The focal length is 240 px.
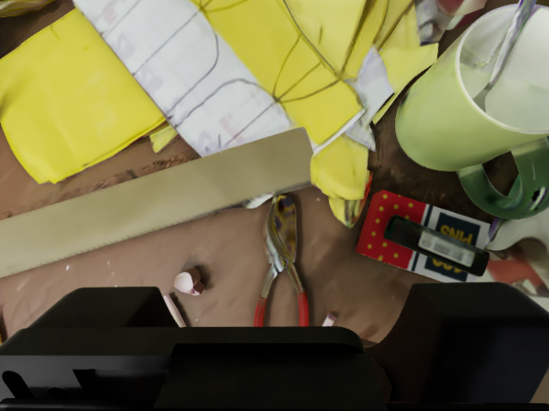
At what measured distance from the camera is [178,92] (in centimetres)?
22.6

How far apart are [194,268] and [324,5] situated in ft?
0.865

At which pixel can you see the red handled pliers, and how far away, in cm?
(285, 218), 22.0 cm

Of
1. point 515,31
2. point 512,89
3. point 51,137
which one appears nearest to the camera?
point 515,31

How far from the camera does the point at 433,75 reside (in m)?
0.174

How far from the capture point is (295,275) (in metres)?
0.212

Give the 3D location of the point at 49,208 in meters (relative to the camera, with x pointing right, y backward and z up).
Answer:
(-0.211, -0.229, -0.003)

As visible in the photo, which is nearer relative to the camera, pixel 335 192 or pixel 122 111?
pixel 335 192

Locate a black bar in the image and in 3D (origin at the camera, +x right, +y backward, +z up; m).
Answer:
(475, 266), at (0.153, -0.186, -0.046)

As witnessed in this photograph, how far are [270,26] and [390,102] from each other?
0.129 metres

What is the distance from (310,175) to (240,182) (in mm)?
64

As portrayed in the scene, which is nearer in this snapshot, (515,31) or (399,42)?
(515,31)

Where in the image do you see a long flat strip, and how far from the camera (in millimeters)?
[80, 228], 226 millimeters

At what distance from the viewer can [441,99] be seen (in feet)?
0.545

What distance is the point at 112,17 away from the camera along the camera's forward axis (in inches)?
9.10

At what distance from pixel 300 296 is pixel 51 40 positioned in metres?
0.348

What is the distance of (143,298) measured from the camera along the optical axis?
0.048m

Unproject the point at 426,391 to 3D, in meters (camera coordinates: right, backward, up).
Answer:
(0.029, -0.047, -0.036)

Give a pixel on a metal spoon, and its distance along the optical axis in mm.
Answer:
[517, 19], 155 mm

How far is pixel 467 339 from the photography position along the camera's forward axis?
0.134 ft

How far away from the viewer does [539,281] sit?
0.670 ft
